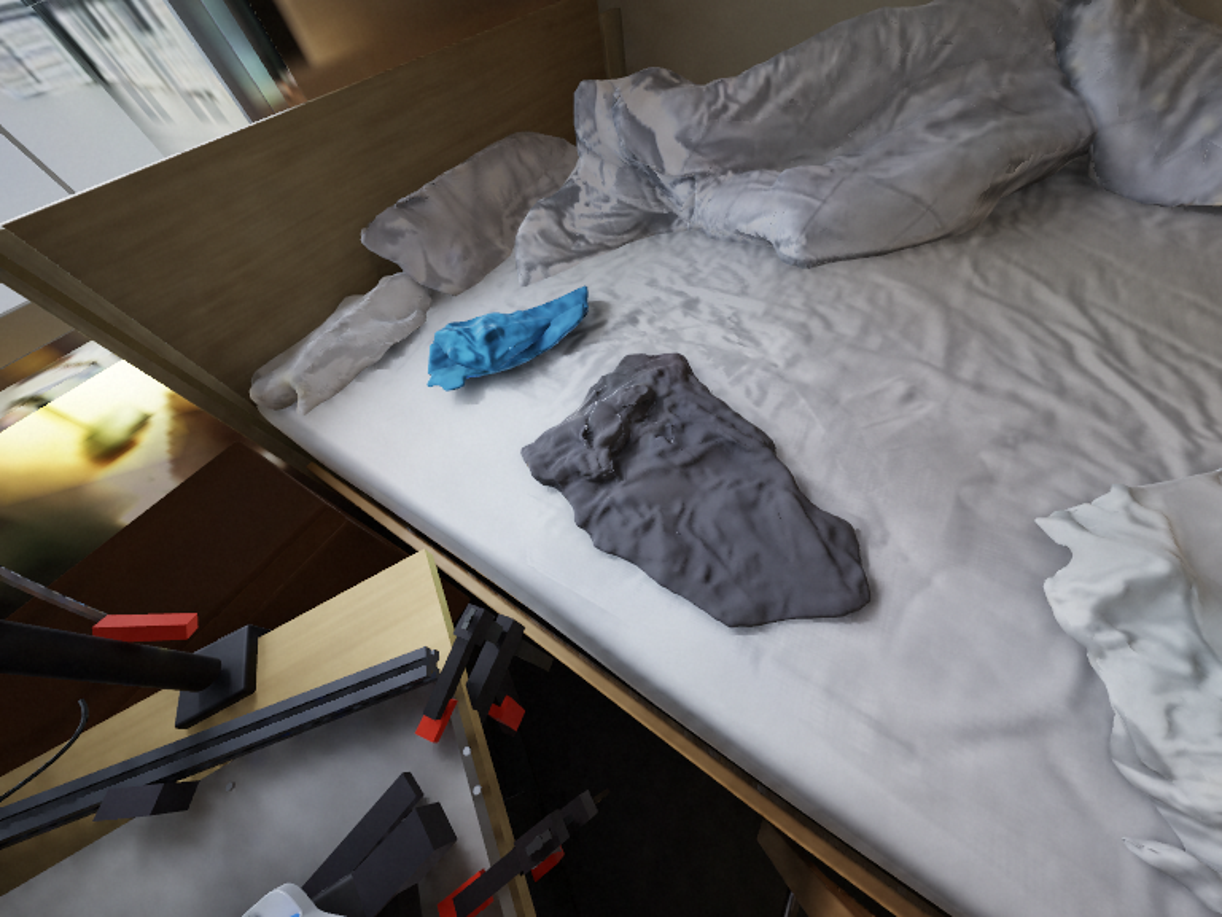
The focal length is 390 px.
Grasp planning: width of the crumpled pale bedding at x=303, y=373? (in centimeters) A rough figure will do. Tell me briefly. -> 11 cm, roughly.
Check whether the dark gray shirt at x=719, y=475 measures more than 40 cm from side to side. -> No.
What's the real length of the dark gray shirt at x=719, y=475, longest dimension? (in centimeters) A rough figure will do. Tell me briefly. -> Approximately 42 cm.
How much distance lies between the crumpled duvet at x=829, y=126 and the crumpled pale bedding at x=303, y=373, point to point? (in centimeters) A rough figure will do. Tell me briefly. -> Roughly 117 cm.
